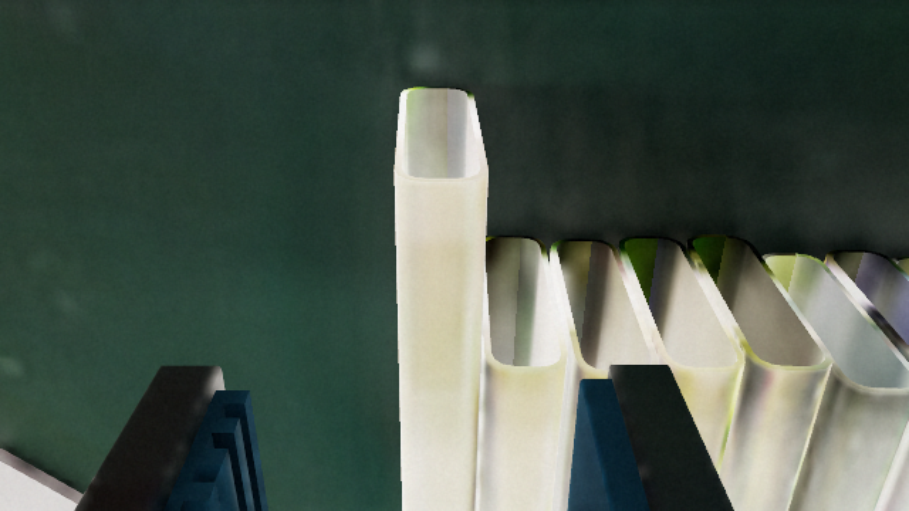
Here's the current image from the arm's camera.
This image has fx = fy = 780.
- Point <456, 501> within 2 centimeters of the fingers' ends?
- no
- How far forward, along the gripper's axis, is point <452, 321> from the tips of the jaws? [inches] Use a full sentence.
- The gripper's remaining advance to be level with point <452, 321> is 1.0 inches.
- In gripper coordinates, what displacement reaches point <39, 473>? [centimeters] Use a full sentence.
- Using the gripper's own axes, the move from the fingertips to point <39, 473> is 8.8 centimeters left, 6.7 centimeters down and 6.8 centimeters forward.
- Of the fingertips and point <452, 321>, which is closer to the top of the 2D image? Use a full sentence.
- Point <452, 321> is nearer the top of the 2D image than the fingertips.
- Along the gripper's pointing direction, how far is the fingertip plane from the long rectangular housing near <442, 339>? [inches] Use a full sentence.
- Depth-wise, along the approach, the long rectangular housing near <442, 339> lies in front of the fingers by 1.0 inches.
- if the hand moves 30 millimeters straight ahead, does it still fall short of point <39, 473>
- yes
